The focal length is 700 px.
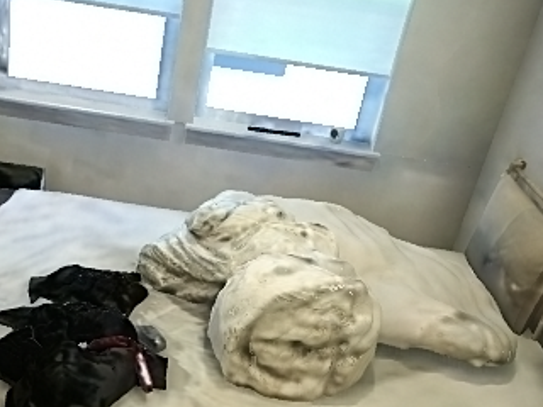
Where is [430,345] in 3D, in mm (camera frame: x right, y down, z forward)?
(505, 460, 2329)

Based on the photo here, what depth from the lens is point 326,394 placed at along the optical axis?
83.73 inches

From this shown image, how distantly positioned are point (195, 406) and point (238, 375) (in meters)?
0.166

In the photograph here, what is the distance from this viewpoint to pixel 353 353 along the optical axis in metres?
2.125

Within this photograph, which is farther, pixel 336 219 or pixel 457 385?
pixel 336 219

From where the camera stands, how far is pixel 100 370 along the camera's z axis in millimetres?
1824

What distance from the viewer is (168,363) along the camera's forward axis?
6.877ft

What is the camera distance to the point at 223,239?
7.689 feet

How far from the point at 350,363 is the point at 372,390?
0.153 m

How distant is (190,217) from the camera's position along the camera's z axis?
2455 mm

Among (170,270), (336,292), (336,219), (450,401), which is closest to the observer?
(336,292)

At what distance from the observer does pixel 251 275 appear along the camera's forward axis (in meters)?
2.102

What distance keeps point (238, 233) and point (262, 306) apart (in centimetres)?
37.6

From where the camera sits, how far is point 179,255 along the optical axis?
2.428 m

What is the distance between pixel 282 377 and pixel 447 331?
0.596 metres

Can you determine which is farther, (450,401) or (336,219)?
(336,219)

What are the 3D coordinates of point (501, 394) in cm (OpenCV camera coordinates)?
(72.5, 61.2, 232.7)
